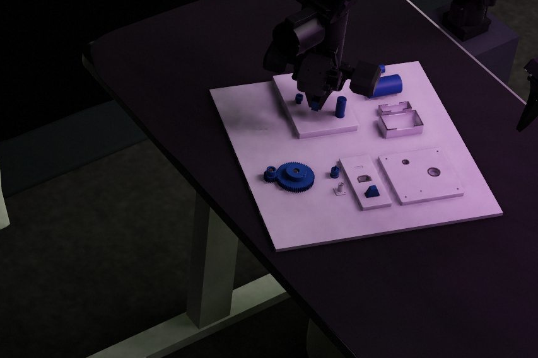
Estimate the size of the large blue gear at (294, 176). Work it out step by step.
Actual span: about 5.9 cm
Edges: (277, 174), (313, 180)
Apparent span = sqrt((313 - 277)^2 + (180 - 174)^2) = 36 px
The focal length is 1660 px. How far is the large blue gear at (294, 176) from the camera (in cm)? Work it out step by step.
Depth = focal length * actual span / apparent span = 1660 * 5.9 / 36 = 272.1 cm
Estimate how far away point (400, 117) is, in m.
2.795
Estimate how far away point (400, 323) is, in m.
2.488
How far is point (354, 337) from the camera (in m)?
2.461
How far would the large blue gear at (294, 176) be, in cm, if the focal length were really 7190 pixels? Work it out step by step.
Depth = focal length * actual span / apparent span = 7190 * 5.9 / 36 = 1178.4 cm
